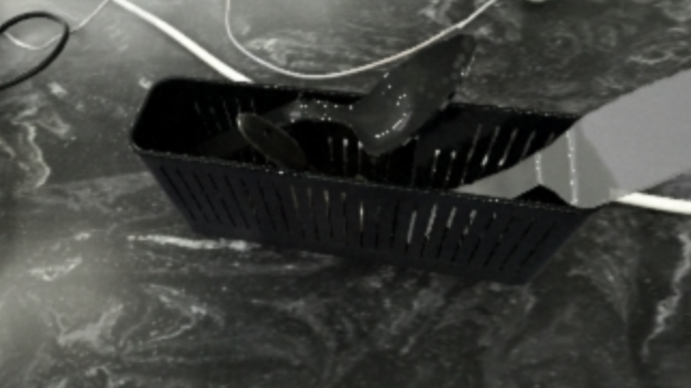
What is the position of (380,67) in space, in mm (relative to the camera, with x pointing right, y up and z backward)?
(28, 117, -458)

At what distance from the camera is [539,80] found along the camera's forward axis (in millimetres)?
446

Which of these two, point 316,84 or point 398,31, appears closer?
point 316,84

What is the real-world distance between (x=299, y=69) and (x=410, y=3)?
0.140 metres

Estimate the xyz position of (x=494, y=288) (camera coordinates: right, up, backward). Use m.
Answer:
(0.098, -0.064, -0.344)

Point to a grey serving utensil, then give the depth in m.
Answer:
[591, 172], 0.255 m

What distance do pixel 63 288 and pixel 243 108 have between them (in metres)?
0.191

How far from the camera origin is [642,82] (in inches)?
17.41

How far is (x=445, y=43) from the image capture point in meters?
0.238

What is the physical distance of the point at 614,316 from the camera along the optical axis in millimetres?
334

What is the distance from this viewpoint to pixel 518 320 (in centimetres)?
33.2

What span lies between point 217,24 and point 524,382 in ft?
1.377

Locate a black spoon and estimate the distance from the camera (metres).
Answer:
(393, 106), 0.269 metres

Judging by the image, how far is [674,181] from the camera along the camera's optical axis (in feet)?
1.276

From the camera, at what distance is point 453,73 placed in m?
0.234

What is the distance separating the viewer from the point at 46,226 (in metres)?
0.371

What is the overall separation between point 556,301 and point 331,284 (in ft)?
0.492

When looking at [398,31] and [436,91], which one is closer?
[436,91]
